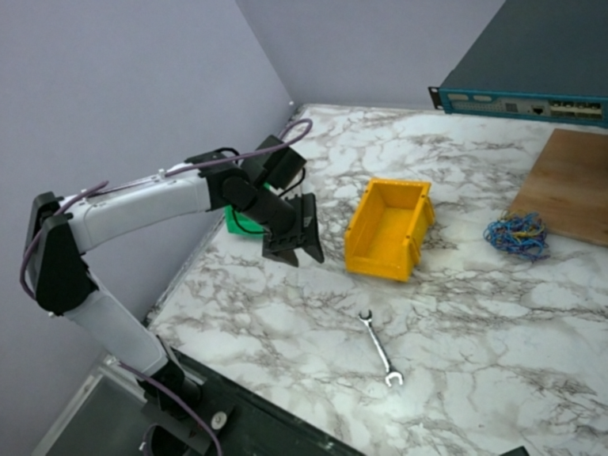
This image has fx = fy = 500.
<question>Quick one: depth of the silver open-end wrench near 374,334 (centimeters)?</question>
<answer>84.4 centimetres</answer>
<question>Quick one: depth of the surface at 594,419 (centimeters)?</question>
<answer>64.8 centimetres</answer>
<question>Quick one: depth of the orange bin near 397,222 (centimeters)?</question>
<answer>97.5 centimetres</answer>
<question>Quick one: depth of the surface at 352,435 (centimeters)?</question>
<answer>76.3 centimetres</answer>
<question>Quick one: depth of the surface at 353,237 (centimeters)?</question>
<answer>91.1 centimetres</answer>
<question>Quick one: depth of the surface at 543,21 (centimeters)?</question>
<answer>68.9 centimetres</answer>
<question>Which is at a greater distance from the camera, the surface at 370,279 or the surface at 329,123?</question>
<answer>the surface at 329,123</answer>
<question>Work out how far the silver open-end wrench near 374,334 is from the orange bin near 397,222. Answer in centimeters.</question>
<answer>24.0 centimetres</answer>
